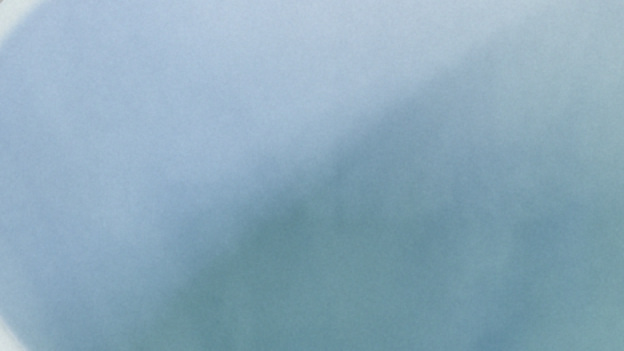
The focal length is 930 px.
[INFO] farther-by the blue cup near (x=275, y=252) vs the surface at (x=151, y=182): 2 cm
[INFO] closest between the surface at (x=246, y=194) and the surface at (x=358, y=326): the surface at (x=246, y=194)
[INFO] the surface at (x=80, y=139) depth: 11 cm
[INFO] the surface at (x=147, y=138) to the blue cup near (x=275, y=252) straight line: 3 cm
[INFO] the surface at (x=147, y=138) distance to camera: 12 cm
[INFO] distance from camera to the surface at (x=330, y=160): 14 cm
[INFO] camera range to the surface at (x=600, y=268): 12 cm
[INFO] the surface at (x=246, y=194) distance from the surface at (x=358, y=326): 4 cm
